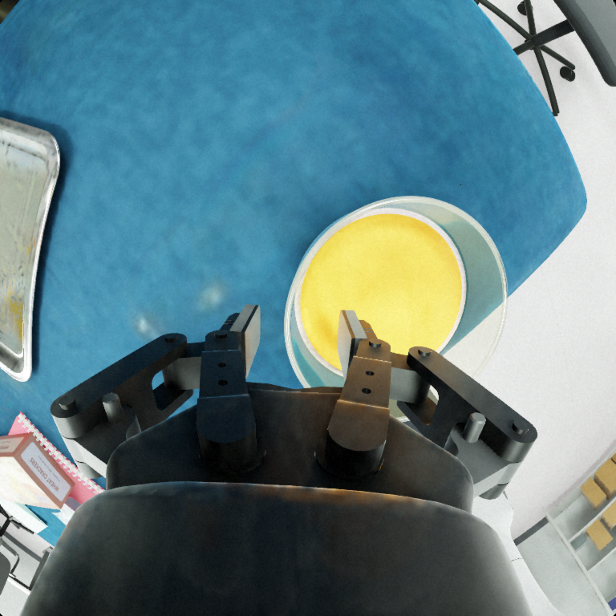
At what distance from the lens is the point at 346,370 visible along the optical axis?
0.410 feet

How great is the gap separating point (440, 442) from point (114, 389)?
10.3 centimetres

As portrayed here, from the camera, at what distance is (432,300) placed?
0.618ft

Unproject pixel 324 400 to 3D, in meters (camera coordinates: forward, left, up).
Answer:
(0.078, -0.004, -0.025)

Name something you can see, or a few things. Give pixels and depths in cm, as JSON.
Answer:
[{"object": "red spiral notebook", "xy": [22, 424], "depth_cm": 23.3}, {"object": "office chair", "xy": [548, 84], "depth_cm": 65.8}]

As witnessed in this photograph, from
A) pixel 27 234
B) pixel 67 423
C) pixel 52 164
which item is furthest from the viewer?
pixel 27 234

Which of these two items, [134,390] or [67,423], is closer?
[67,423]

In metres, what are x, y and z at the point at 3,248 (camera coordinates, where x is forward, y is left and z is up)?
(0.176, 0.293, 0.057)

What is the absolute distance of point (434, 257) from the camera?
17.9 centimetres

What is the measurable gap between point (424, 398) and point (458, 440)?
0.036 meters

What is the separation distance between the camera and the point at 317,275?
0.178 metres

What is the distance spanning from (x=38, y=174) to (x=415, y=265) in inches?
12.21

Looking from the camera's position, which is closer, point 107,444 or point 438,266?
point 107,444

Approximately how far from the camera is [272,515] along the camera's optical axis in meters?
0.020

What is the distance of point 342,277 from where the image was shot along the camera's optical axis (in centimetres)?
17.9

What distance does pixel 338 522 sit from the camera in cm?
2.0

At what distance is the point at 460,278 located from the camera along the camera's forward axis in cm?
18.5
